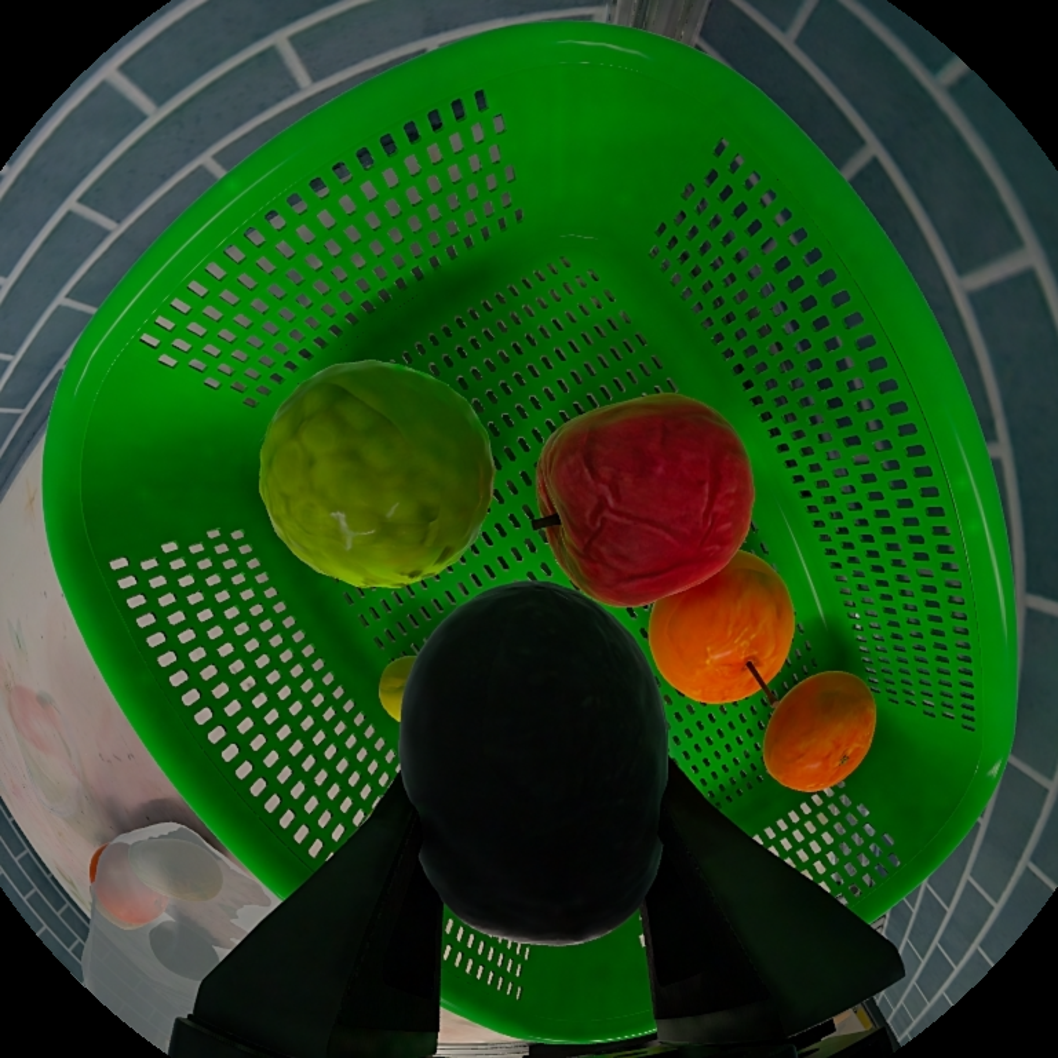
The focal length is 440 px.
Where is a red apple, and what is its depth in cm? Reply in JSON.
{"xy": [615, 536], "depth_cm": 11.5}
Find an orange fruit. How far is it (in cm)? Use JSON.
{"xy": [831, 741], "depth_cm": 13.9}
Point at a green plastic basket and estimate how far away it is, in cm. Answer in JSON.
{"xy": [128, 496], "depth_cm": 11.0}
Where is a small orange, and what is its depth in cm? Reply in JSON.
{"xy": [715, 664], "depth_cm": 13.8}
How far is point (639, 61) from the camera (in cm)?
7.3
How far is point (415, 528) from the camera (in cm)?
11.4
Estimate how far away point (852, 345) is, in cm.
9.7
